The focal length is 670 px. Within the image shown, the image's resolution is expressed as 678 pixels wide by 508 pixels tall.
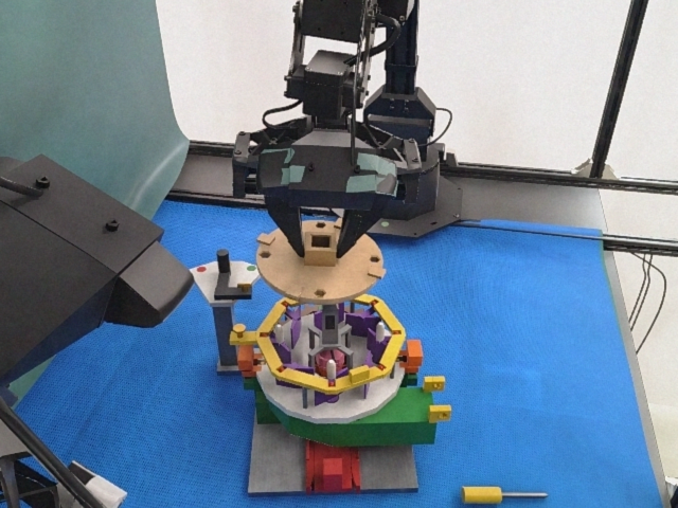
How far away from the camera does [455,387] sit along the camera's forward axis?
0.759 meters

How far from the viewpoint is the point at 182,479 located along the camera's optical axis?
26.08 inches

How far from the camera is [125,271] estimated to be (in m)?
0.236

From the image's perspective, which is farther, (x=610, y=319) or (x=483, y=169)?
(x=483, y=169)

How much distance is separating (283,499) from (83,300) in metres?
0.472

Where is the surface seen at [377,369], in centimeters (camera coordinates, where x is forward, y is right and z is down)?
(62.9, 3.6, 10.9)

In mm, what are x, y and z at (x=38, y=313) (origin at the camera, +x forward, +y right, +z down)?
(228, -102, 20)

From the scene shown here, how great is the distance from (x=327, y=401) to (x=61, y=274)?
0.445 meters

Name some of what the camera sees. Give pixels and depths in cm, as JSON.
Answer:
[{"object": "ring", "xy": [315, 384], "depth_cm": 61.4}, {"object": "yellow-handled pin", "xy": [470, 497], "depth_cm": 63.0}]

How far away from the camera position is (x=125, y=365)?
0.787 metres

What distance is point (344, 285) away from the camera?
0.584m

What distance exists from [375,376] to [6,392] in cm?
41.3

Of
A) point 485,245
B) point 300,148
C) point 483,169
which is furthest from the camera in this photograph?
point 483,169

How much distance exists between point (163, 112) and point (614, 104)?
73.0 cm

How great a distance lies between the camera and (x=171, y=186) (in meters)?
1.076

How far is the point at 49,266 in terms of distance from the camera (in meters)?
0.229

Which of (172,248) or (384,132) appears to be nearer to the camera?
(384,132)

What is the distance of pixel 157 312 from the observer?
237 mm
